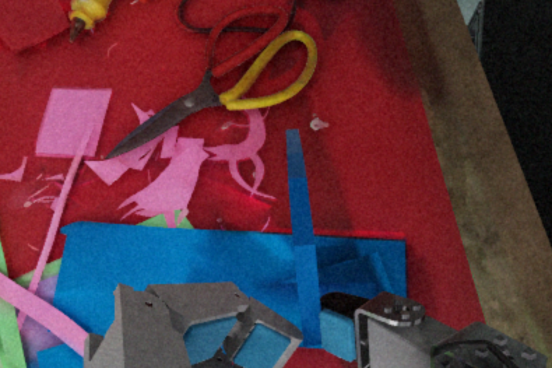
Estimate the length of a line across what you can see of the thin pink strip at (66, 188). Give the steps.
Physical size ≈ 14.5 cm
Edges: (30, 292), (90, 123)
Apparent size = √((90 - 30)² + (292 - 123)²) = 179 px
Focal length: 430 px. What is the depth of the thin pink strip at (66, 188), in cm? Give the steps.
Depth = focal length × physical size / apparent size = 430 × 14.5 / 179 = 34.8 cm
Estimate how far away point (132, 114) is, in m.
0.375
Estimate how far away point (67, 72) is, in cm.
39.1
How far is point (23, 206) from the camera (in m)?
0.354
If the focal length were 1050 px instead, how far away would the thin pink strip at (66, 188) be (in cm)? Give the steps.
Depth = focal length × physical size / apparent size = 1050 × 14.5 / 179 = 85.1 cm
